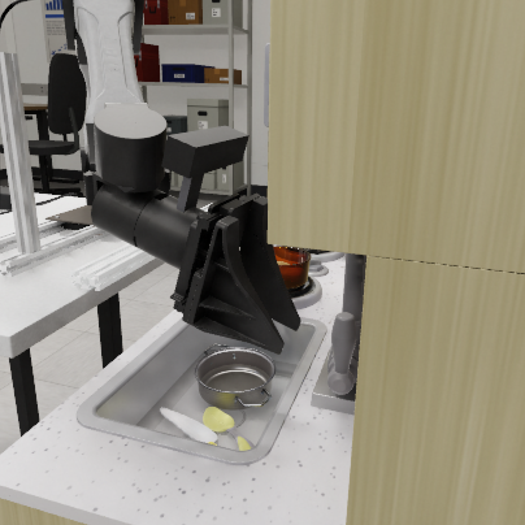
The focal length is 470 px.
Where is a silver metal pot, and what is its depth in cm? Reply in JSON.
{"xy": [234, 369], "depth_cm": 61.7}
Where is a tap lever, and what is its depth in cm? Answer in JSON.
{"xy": [339, 337], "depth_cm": 40.2}
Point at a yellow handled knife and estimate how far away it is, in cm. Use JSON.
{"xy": [192, 425], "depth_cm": 50.4}
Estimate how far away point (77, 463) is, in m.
0.371
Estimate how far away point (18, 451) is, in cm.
38.1
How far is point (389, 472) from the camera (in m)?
0.253
